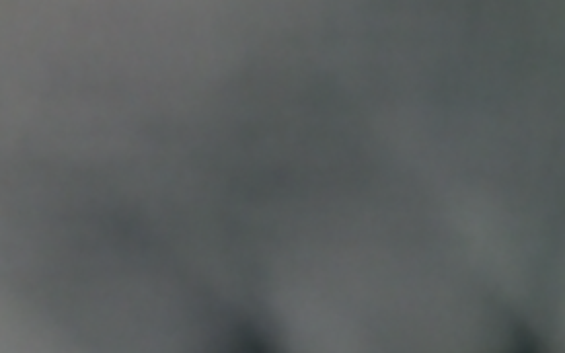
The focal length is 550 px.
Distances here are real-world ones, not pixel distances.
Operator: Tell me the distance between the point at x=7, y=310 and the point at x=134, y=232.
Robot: Close to 2.3 centimeters.
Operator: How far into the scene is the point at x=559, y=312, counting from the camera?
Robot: 6.7 centimeters, roughly.
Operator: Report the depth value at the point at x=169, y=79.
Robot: The camera is 7.5 centimeters from the point at x=169, y=79.
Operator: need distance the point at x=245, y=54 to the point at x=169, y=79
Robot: Somewhere around 1.0 centimeters.
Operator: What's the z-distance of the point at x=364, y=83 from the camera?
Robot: Approximately 6.9 centimeters.
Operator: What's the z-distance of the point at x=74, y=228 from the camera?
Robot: 8.1 centimeters from the camera.
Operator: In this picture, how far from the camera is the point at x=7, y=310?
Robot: Its depth is about 8.6 centimeters.
